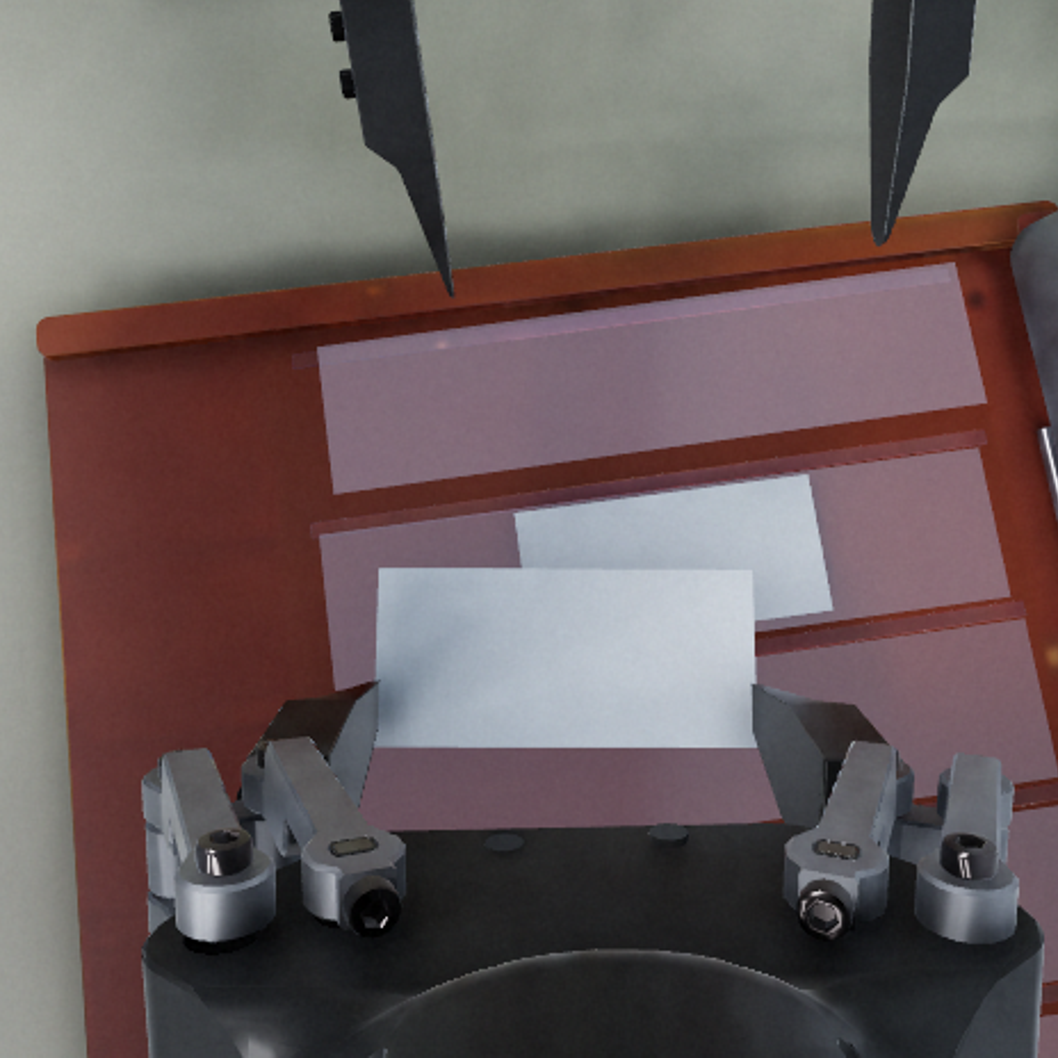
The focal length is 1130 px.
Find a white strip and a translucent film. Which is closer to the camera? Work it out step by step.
White strip: pixel (470, 632), depth ≈ 22.8 cm
Translucent film: pixel (924, 536), depth ≈ 29.0 cm
Depths: 22.8 < 29.0
Answer: white strip
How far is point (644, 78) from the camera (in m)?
0.330
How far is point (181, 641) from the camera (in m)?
0.282
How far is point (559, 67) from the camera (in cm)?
33.0
